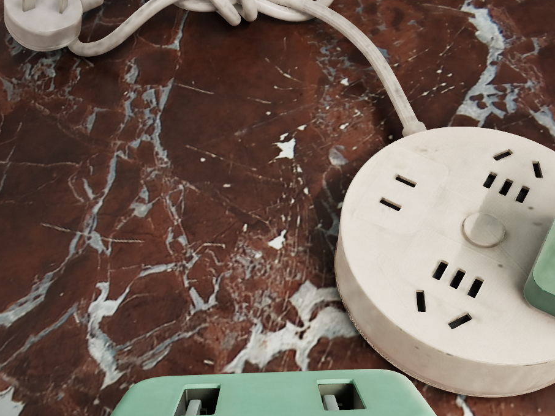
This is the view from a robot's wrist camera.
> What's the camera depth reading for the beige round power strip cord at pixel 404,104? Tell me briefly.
Approximately 29.1 cm.
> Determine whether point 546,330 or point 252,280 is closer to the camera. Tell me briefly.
Point 546,330 is closest.
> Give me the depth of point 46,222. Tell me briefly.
Around 27.7 cm.
